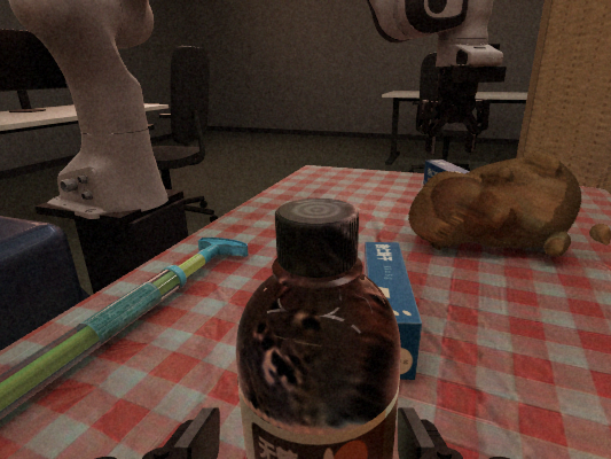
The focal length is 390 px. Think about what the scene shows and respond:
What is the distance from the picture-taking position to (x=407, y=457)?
0.506 ft

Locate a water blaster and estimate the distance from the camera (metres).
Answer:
(0,395), 0.303 metres

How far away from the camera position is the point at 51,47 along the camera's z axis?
611 millimetres

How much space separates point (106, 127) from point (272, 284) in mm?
657

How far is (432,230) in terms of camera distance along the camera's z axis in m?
0.532

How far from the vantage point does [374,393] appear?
13.2 centimetres

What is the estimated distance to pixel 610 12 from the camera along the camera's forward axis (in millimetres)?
838

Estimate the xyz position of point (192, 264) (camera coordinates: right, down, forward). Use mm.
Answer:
(-142, 44, 505)

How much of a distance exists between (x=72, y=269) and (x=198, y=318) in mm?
348

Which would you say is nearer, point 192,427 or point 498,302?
point 192,427

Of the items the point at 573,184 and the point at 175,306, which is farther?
the point at 573,184

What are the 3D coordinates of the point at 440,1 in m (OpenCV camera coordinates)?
(0.223, -0.373, 0.635)

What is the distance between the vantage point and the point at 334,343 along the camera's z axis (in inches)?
4.94

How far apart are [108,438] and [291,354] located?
247 mm

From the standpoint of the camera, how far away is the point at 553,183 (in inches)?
19.74

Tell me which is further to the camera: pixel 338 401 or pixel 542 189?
pixel 542 189

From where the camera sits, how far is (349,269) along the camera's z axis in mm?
133

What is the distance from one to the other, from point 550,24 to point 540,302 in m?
0.943
